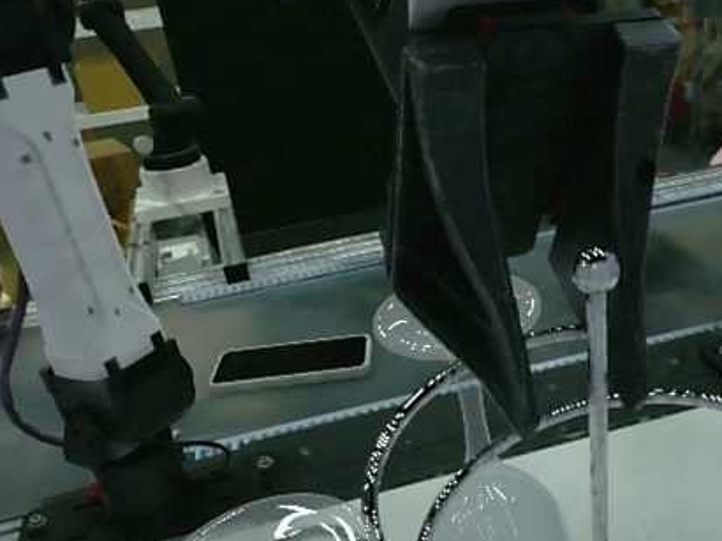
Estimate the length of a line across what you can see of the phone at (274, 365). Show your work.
Real span ≈ 16.3 cm
Edges: (213, 373), (371, 354)
Span in pixels = √((371 - 213)² + (373 - 354)²) = 159 px
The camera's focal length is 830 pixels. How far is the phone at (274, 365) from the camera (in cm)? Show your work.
Depth = focal length × real span / span in pixels = 830 × 16.3 / 159 = 85.1 cm
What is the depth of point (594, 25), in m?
0.254
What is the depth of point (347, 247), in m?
1.175
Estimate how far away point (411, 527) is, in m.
0.629
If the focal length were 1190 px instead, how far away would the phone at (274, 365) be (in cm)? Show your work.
Depth = focal length × real span / span in pixels = 1190 × 16.3 / 159 = 122.0 cm
